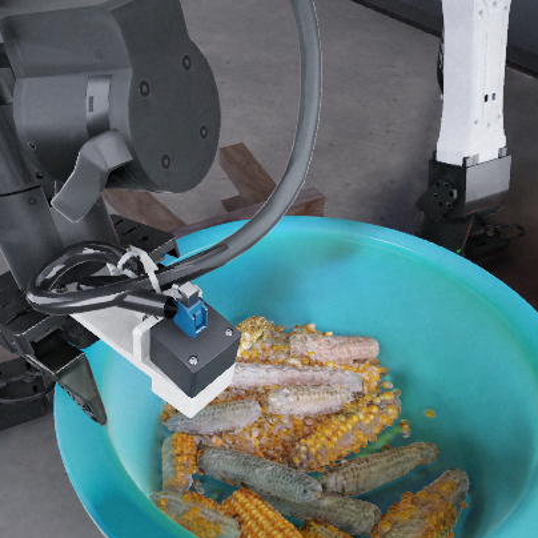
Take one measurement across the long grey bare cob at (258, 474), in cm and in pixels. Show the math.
Actual size ≈ 2.9 cm
Edge pixels: (254, 491), (263, 458)
Size in pixels = √((263 - 254)² + (491 - 458)²) = 34 px
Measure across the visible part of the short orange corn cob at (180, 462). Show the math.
Actual size ≈ 3.1 cm
Edge pixels: (162, 462), (195, 462)
Size in pixels = 195 - 162 = 33 px
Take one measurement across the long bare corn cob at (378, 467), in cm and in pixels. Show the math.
Actual size ≈ 2.9 cm
Edge pixels: (375, 452), (382, 484)
Size in pixels = √((382 - 375)² + (484 - 452)²) = 33 px
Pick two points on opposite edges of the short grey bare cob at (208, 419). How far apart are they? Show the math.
Actual size ≈ 9.2 cm
Edge pixels: (166, 427), (260, 411)
Size in pixels = √((260 - 166)² + (427 - 411)²) = 95 px
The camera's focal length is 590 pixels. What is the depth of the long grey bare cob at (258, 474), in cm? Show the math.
Depth = focal length · actual size / size in pixels = 590 · 2.9 / 34 = 50.3 cm
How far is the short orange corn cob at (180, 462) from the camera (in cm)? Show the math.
Depth = focal length · actual size / size in pixels = 590 · 3.1 / 33 = 55.4 cm
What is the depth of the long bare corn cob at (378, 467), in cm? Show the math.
Depth = focal length · actual size / size in pixels = 590 · 2.9 / 33 = 51.8 cm
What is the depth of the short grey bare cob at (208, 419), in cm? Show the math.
Depth = focal length · actual size / size in pixels = 590 · 9.2 / 95 = 57.1 cm
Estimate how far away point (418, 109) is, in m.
1.15
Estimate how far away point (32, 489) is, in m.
0.55
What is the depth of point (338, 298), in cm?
65.6
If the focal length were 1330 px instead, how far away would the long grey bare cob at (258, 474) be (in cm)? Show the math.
Depth = focal length · actual size / size in pixels = 1330 · 2.9 / 34 = 113.4 cm
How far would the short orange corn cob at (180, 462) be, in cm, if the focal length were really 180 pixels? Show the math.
Depth = focal length · actual size / size in pixels = 180 · 3.1 / 33 = 16.9 cm
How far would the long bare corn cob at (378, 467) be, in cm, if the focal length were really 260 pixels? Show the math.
Depth = focal length · actual size / size in pixels = 260 · 2.9 / 33 = 22.8 cm
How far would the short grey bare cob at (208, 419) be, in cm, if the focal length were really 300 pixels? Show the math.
Depth = focal length · actual size / size in pixels = 300 · 9.2 / 95 = 29.1 cm
